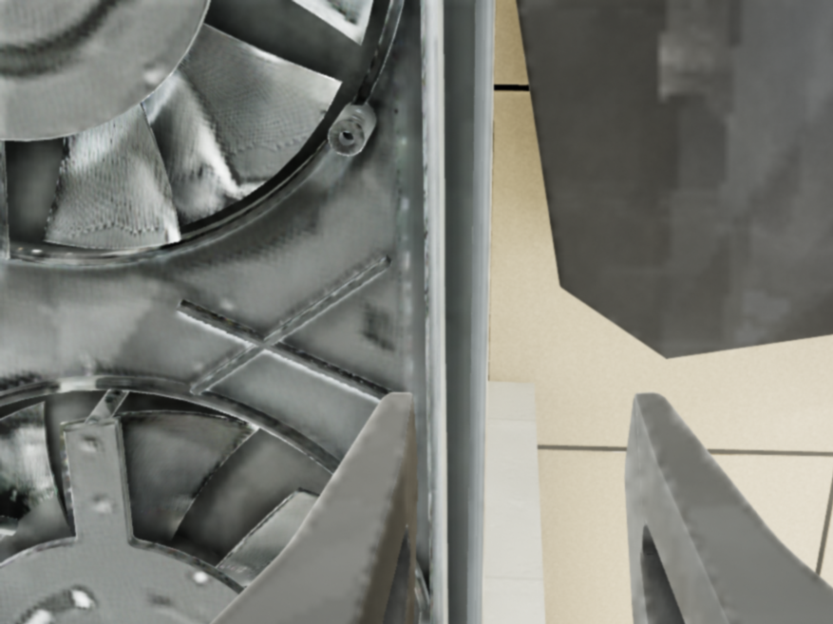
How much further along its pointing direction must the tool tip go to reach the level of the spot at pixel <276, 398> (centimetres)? 2.6 cm
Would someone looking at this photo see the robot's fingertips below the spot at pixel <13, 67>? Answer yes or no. yes
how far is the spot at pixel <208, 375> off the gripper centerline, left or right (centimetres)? left: 4.5 cm
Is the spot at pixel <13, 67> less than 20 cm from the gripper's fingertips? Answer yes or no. yes
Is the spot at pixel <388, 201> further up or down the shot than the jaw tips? up
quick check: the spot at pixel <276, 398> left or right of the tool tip left
